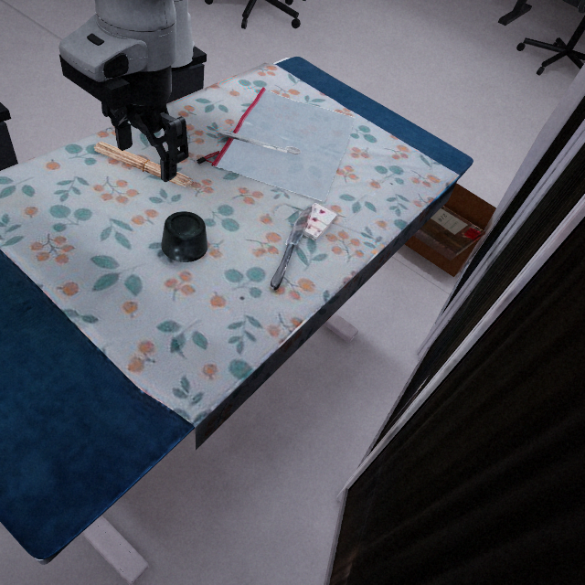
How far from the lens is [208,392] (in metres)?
0.665

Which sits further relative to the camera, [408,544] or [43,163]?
[43,163]

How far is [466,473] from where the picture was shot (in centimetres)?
60.7

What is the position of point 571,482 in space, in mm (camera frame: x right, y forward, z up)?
(233, 405, -158)

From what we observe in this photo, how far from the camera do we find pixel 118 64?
0.536m

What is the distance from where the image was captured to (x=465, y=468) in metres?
0.614

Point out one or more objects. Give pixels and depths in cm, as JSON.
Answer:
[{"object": "long-handled spoon", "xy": [240, 137], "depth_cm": 103.2}, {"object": "knife", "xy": [284, 262], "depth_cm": 82.5}, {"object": "dark cup", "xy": [186, 236], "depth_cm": 77.2}, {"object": "zip bag", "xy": [316, 175], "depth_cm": 101.4}]

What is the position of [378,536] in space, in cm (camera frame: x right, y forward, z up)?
(15.5, 87.4, -43.8)

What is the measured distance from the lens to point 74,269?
753 millimetres

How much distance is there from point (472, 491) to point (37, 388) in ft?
1.826

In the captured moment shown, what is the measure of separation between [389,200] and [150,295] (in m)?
0.533

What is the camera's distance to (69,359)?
659mm

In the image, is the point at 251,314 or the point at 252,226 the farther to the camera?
the point at 252,226

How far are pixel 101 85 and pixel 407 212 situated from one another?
0.642m

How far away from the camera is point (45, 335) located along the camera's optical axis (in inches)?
26.58

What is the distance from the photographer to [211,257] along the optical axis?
0.821m

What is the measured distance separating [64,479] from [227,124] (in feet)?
2.581

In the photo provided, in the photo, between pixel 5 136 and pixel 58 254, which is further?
pixel 5 136
